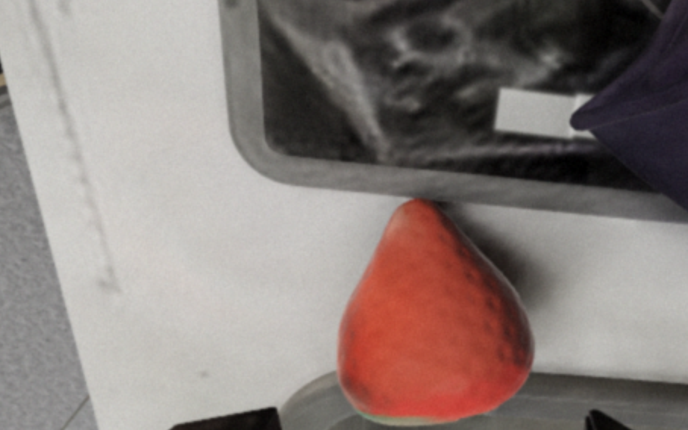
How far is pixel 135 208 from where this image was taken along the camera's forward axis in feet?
0.450

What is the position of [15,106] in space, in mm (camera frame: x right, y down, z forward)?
(-61, -22, 131)

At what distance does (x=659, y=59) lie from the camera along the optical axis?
0.085m

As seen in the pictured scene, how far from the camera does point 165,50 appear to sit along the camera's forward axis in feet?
0.386

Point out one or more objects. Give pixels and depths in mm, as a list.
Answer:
- red strawberry [429, 321]: 97 mm

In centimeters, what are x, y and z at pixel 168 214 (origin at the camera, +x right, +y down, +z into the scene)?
(-3.5, 0.0, 13.6)

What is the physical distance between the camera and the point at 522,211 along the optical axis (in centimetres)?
11.8

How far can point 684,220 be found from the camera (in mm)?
106

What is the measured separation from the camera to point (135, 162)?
0.131 metres

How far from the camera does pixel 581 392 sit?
5.25 inches

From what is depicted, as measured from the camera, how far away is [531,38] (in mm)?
96
